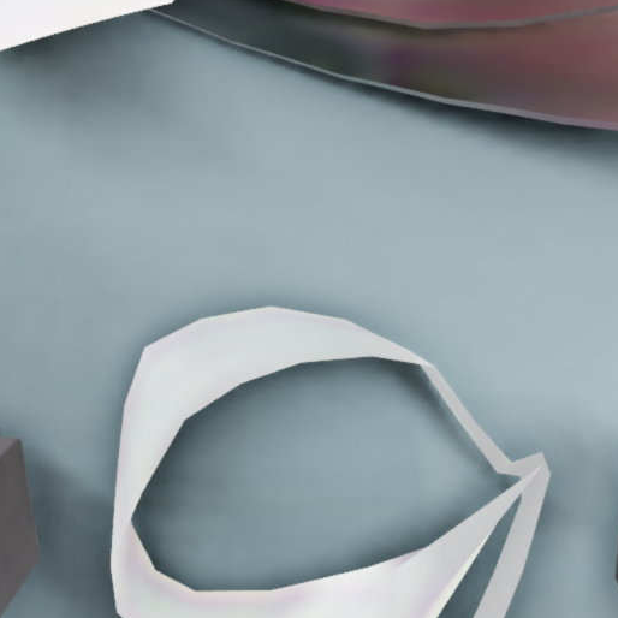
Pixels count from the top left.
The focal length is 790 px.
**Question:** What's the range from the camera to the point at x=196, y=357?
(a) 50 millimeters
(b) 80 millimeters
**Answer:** (b)

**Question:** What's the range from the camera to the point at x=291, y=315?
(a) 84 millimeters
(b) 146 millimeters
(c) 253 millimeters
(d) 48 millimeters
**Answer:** (a)

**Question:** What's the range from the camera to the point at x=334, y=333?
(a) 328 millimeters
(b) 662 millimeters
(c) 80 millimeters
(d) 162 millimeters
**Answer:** (c)

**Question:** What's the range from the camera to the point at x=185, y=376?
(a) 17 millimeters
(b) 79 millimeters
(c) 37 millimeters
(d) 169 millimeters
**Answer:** (b)

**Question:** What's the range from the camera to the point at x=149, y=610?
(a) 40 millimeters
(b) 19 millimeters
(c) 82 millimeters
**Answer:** (c)

